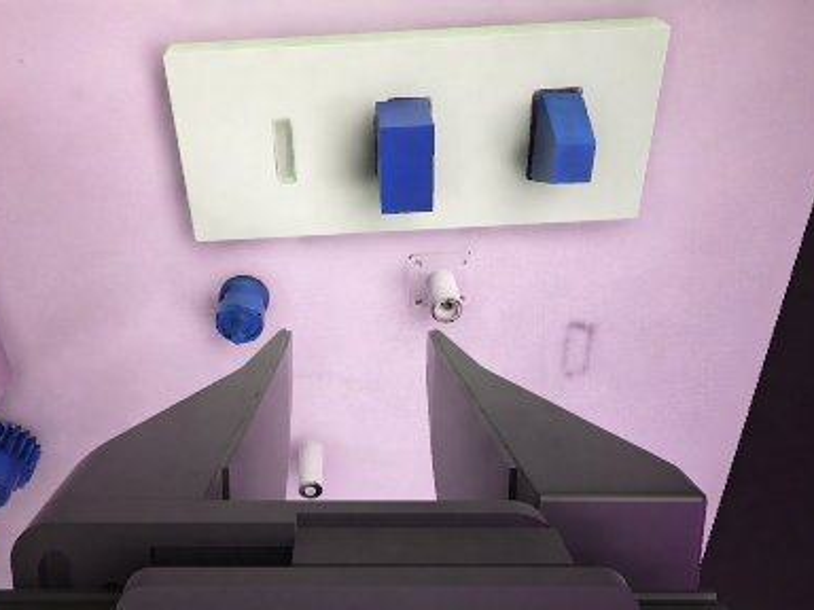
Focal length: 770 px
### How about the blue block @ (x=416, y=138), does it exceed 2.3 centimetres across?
No

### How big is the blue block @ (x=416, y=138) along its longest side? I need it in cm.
It's about 2.7 centimetres long.

